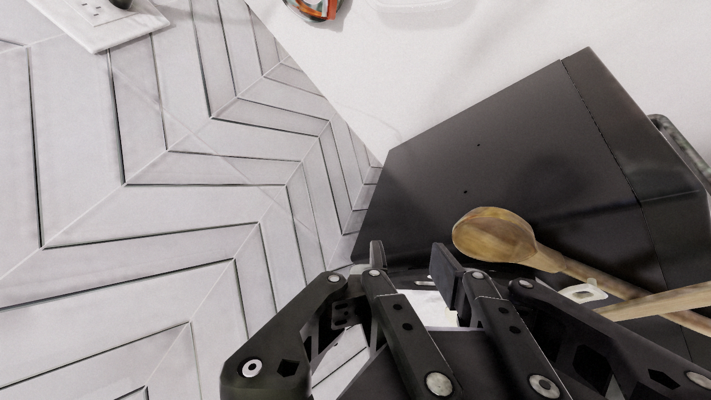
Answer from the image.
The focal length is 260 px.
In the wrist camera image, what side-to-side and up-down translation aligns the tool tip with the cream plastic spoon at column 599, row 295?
right: 18.6 cm; down: 6.5 cm
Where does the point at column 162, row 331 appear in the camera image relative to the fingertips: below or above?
below
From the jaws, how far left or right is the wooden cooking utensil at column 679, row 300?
right: 25.6 cm
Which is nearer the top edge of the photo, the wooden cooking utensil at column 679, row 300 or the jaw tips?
the jaw tips
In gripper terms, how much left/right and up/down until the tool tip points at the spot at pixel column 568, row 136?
right: 20.8 cm; up: 7.1 cm
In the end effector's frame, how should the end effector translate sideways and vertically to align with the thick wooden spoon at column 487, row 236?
right: 10.9 cm; down: 3.1 cm
